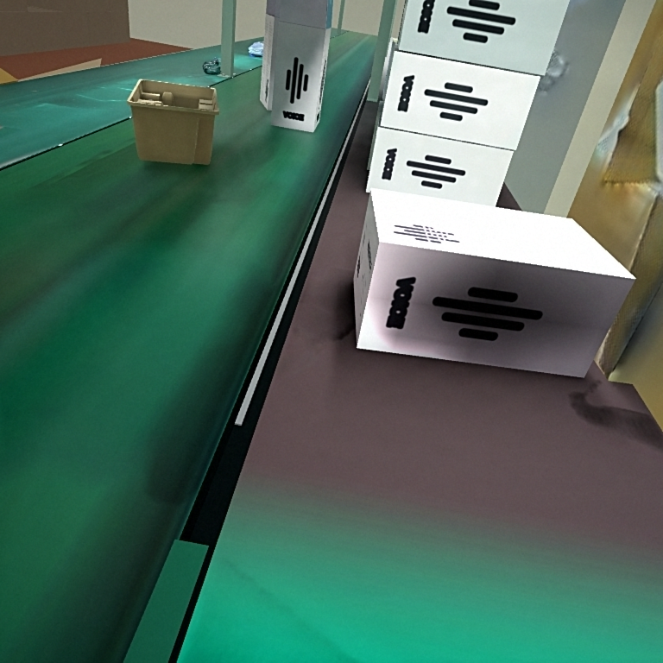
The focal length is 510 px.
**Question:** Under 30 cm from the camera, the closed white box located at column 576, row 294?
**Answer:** no

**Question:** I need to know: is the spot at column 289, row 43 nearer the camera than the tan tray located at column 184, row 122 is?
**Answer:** no

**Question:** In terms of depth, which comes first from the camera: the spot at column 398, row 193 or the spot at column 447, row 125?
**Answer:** the spot at column 398, row 193

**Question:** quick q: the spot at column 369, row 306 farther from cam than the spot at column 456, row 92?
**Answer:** no

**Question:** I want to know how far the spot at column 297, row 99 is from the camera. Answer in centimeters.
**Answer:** approximately 124.6 cm

